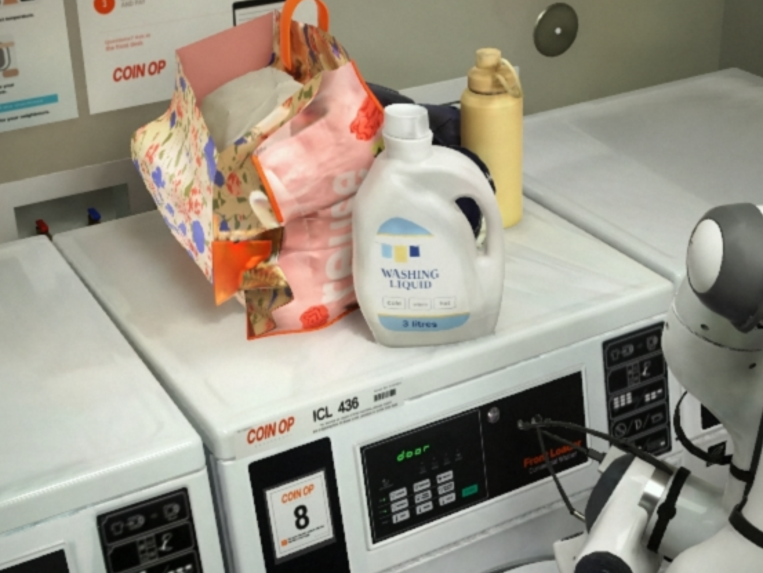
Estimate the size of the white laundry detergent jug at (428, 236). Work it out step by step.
Physical span ≈ 26.9 cm
Edge pixels: (428, 135), (428, 346)
Span in pixels = 346 − 135 = 211 px
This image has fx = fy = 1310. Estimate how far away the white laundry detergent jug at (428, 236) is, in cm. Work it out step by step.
Depth = focal length × physical span ÷ span in pixels = 1310 × 26.9 ÷ 211 = 167.0 cm
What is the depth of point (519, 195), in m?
1.943
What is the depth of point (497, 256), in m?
1.626
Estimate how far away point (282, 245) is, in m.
1.686
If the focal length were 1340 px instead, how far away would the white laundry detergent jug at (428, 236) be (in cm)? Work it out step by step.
Depth = focal length × physical span ÷ span in pixels = 1340 × 26.9 ÷ 211 = 170.8 cm
